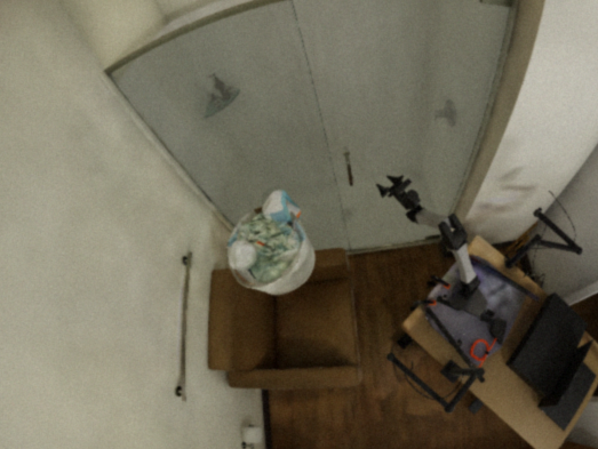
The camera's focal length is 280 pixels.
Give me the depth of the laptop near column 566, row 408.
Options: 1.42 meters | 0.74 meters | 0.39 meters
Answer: 0.74 meters
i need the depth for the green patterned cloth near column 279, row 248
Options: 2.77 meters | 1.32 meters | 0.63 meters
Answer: 1.32 meters
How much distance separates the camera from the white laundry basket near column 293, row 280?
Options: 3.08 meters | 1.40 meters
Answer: 1.40 meters
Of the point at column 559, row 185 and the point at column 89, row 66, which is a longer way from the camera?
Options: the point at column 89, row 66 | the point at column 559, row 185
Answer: the point at column 559, row 185
